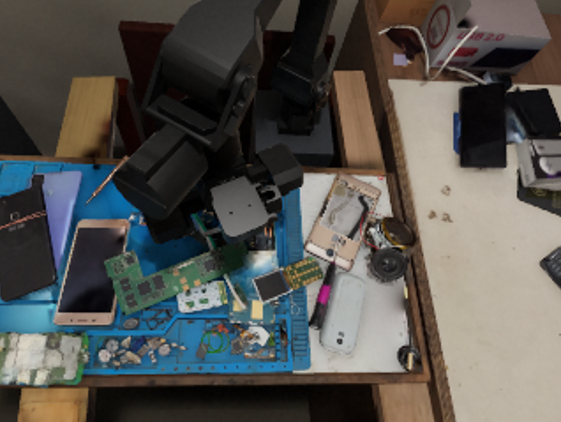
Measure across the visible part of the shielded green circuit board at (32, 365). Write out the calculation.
Real span ≈ 6.2 cm
Opposite edges: (32, 334), (32, 386)
Span in pixels = 386 - 334 = 52 px
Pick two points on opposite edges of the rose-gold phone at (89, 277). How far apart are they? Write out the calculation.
Real span ≈ 15.3 cm
Opposite edges: (82, 326), (99, 219)
Span in pixels = √((99 - 82)² + (326 - 219)²) = 108 px
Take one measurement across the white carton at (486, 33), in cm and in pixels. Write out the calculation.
Real span ≈ 21.5 cm
Opposite edges: (430, 9), (534, 55)
Span in pixels = √((534 - 430)² + (55 - 9)²) = 114 px
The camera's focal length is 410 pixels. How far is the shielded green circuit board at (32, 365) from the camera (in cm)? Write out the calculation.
Distance from the camera = focal length · real span / span in pixels = 410 · 6.2 / 52 = 48.9 cm
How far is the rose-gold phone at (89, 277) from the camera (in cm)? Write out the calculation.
Distance from the camera = focal length · real span / span in pixels = 410 · 15.3 / 108 = 58.1 cm
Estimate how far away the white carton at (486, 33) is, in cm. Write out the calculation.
Distance from the camera = focal length · real span / span in pixels = 410 · 21.5 / 114 = 77.3 cm
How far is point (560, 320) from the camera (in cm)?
62.4
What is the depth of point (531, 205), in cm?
70.4
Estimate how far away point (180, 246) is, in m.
0.61
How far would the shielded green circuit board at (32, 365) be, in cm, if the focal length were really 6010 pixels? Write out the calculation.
Distance from the camera = focal length · real span / span in pixels = 6010 · 6.2 / 52 = 716.6 cm
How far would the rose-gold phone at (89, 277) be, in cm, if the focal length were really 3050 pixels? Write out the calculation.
Distance from the camera = focal length · real span / span in pixels = 3050 · 15.3 / 108 = 432.1 cm
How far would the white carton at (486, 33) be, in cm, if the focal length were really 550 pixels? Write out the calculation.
Distance from the camera = focal length · real span / span in pixels = 550 · 21.5 / 114 = 103.7 cm
